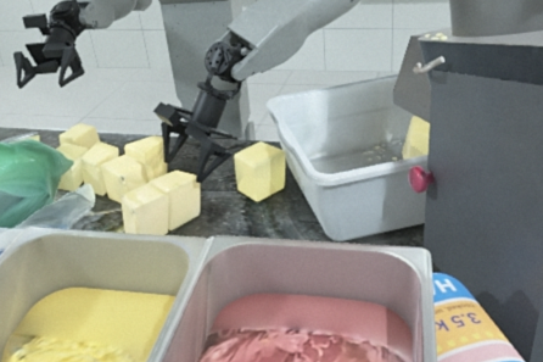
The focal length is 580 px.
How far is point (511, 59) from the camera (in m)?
0.63
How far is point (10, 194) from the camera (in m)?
1.07
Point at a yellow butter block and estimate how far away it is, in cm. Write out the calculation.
Position in the image: (266, 162)
Endpoints: (259, 142), (259, 200)
Apparent span = 200 - 142 = 58 px
Physical span: about 11.8 cm
Depth = focal length * physical span / apparent span = 580 * 11.8 / 58 = 118.0 cm
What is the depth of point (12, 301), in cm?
73.8
